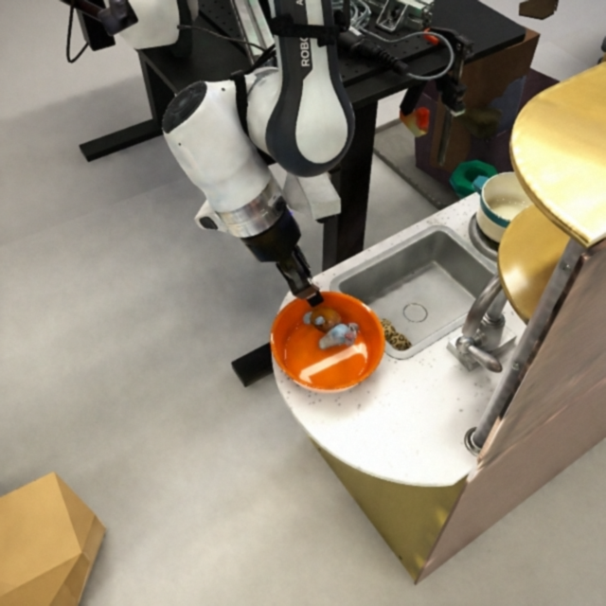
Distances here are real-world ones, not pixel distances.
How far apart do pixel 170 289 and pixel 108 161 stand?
1.980 ft

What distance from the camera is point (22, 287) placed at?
1.744 m

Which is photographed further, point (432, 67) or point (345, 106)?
point (432, 67)

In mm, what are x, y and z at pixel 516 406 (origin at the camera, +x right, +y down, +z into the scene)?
(236, 115, 703)

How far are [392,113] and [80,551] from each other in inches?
67.73

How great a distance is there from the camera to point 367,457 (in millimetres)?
834

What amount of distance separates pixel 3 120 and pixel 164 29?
1.501 meters

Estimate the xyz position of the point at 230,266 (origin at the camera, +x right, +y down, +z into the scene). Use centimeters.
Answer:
(-20.4, -10.3, 179.2)

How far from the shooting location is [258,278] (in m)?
1.764

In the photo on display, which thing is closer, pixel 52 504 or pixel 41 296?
pixel 52 504

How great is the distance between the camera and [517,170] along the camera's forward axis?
551mm

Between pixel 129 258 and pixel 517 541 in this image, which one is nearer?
pixel 517 541

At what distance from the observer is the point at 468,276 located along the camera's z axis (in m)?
1.080

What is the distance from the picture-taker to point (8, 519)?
3.846 ft

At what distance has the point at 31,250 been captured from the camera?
1.828 meters

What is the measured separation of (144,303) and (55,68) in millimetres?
1237

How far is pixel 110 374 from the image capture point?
5.159 feet
